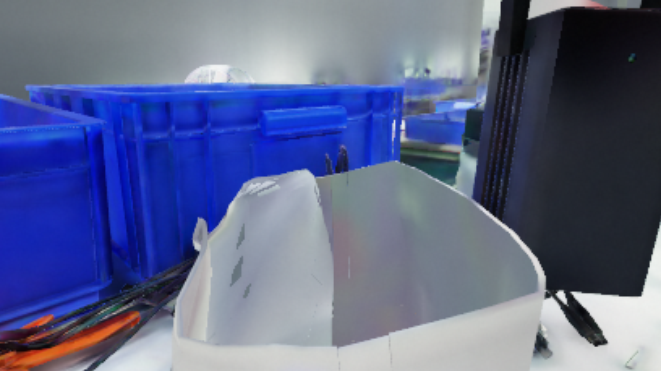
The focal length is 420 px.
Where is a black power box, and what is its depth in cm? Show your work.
Pixel: (595, 216)
Edges: (566, 291), (606, 8)
Span in the image = √((606 − 566)² + (291 − 8)²) = 286 px
Physical span ≈ 14.2 cm
Depth = focal length × physical span / span in the image = 420 × 14.2 / 286 = 20.9 cm
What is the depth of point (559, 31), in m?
0.198
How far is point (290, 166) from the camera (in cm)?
46.6
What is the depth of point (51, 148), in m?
0.313
